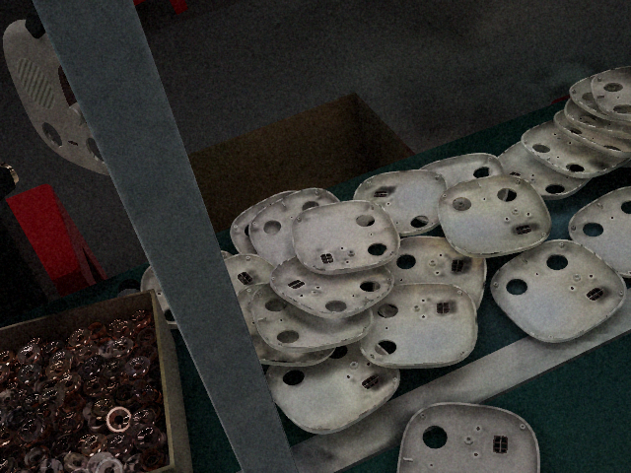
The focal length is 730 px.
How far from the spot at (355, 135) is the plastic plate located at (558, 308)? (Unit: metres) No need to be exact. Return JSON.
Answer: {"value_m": 0.83}
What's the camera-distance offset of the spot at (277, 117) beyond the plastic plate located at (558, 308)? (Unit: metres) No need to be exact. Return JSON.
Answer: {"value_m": 1.75}
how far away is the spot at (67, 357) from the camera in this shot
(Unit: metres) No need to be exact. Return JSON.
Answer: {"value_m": 0.65}
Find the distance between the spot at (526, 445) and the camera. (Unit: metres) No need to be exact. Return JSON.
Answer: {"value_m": 0.57}
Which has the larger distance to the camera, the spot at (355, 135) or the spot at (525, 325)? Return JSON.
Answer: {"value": "spot at (355, 135)"}
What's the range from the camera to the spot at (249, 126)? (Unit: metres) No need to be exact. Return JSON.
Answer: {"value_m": 2.40}
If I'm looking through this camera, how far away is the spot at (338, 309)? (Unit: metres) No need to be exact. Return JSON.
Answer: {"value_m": 0.68}
